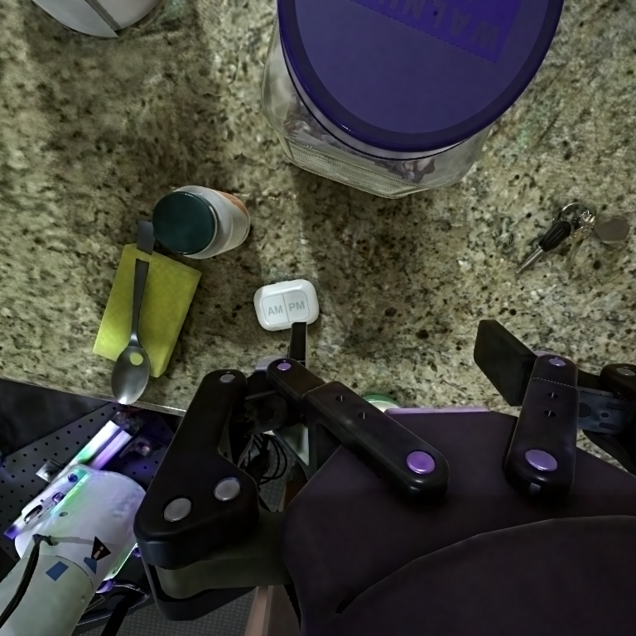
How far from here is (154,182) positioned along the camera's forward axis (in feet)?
1.037

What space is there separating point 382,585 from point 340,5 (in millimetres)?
182

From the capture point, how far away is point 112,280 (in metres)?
0.340

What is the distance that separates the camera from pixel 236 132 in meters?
0.305

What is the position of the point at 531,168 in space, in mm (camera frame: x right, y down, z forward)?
(192, -134, 315)

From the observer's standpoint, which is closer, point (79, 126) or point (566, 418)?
point (566, 418)

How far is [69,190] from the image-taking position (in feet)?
1.041

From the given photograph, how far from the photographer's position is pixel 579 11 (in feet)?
0.926

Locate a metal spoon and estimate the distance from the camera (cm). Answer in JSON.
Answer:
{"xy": [137, 378], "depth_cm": 34.5}

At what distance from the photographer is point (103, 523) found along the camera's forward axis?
526mm

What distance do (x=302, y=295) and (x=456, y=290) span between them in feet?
0.501

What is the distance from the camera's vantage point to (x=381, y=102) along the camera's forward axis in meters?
0.147

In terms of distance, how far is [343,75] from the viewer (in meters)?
0.144

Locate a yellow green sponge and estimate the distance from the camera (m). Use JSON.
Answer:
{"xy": [156, 332], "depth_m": 0.337}

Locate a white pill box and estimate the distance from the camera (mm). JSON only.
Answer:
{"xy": [286, 296], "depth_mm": 324}

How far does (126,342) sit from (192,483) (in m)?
0.309

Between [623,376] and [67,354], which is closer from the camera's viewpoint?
[623,376]

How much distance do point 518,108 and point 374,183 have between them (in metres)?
0.166

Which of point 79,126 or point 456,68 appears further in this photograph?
point 79,126

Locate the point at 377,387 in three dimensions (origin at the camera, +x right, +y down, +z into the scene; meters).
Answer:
(0.063, 0.074, 0.374)
